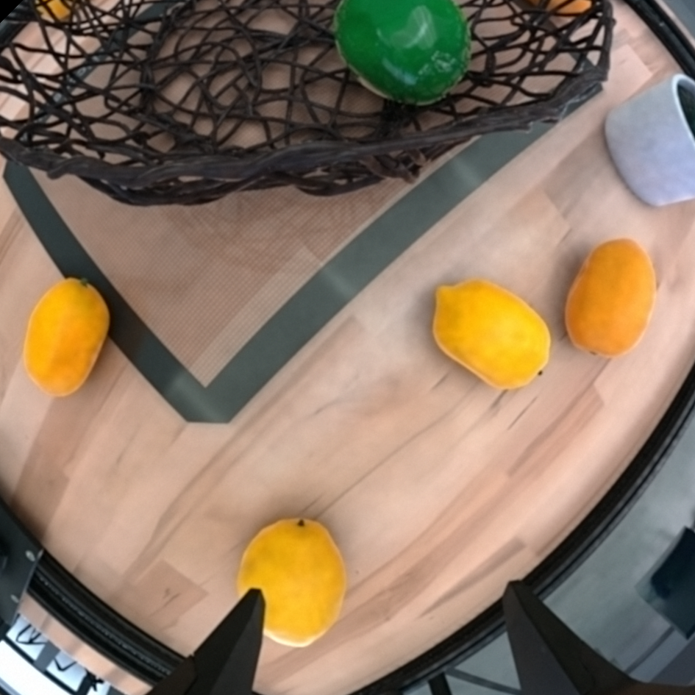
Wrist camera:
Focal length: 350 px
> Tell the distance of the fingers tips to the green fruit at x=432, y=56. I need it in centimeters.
21.6cm in a straight line.
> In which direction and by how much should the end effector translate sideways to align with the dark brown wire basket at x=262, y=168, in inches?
I'd say 1.2in to the left.
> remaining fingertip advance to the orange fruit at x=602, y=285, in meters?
Still 0.099m.
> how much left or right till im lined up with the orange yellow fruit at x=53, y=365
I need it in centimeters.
That's 16.4cm to the left.
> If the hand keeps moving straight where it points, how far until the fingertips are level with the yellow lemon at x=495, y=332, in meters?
0.079m from the fingertips.
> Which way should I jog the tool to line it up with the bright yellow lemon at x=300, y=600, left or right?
Left, judging by the image.
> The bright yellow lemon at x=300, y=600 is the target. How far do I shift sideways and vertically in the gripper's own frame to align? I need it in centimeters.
Go 4.0cm to the left and 5.6cm down.
